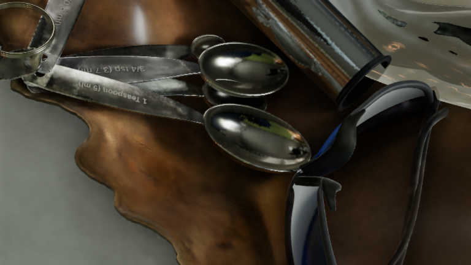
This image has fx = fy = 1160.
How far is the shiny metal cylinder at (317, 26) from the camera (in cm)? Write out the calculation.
Actual size ≈ 3.0 cm
Endpoints: (287, 56), (336, 8)
Size in the image = √((336 − 287)² + (56 − 8)²) = 69 px
Depth = focal length × actual size / size in the image = 1160 × 3.0 / 69 = 50.4 cm
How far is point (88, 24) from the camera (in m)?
0.489
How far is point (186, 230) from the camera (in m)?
0.454
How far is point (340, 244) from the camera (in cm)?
48.5
